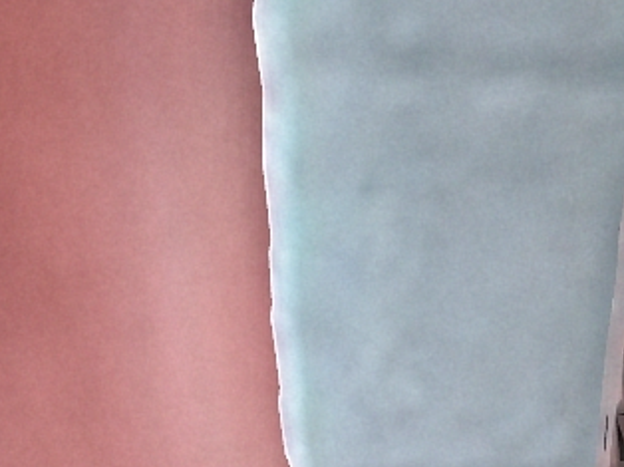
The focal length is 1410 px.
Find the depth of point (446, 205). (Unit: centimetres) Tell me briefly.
Roughly 8.6 cm from the viewpoint.
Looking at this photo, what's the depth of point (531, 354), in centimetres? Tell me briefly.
It's 9.3 cm away.
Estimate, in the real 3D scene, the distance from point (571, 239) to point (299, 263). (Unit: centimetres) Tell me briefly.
I get 1.7 cm.
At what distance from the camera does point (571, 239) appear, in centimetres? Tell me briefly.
Roughly 8.7 cm.
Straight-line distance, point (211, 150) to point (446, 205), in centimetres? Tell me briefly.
1.6 cm or so.
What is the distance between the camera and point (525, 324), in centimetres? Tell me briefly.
9.1 cm, roughly.
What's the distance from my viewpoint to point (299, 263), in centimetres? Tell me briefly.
Maybe 8.9 cm.
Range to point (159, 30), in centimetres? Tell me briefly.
The camera is 8.6 cm from point (159, 30).
